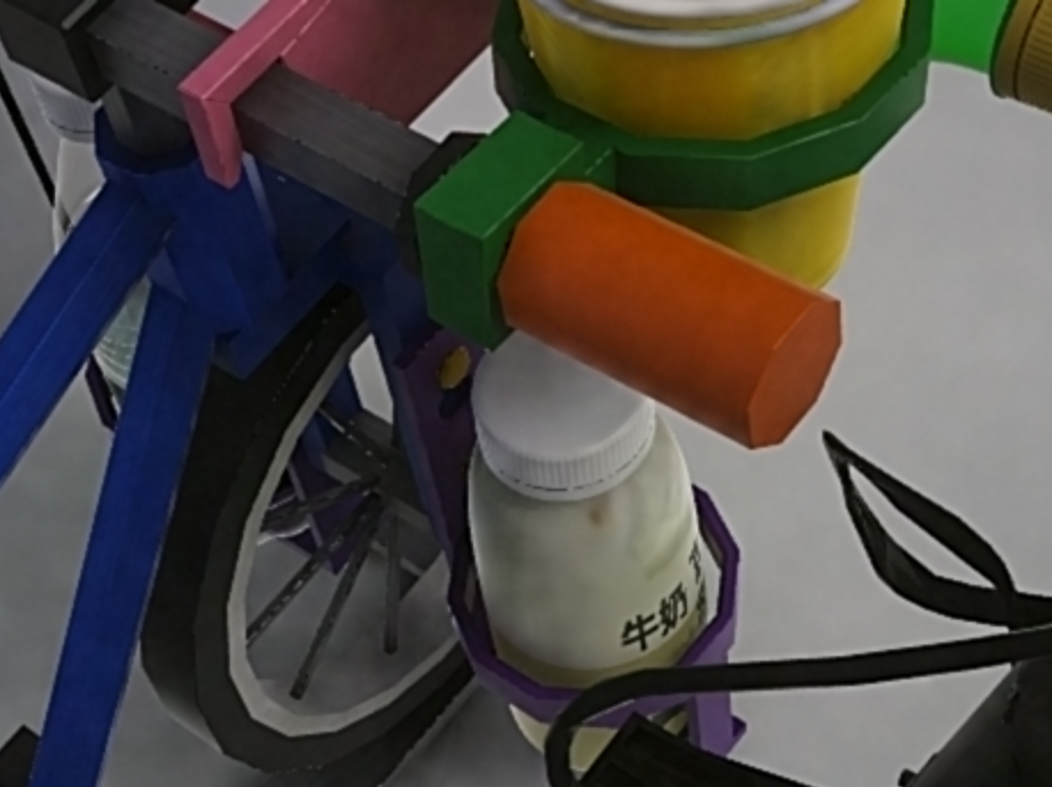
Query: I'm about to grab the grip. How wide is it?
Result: approximately 2.5 cm
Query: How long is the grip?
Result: approximately 5.3 cm
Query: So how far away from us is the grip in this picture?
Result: approximately 31.6 cm
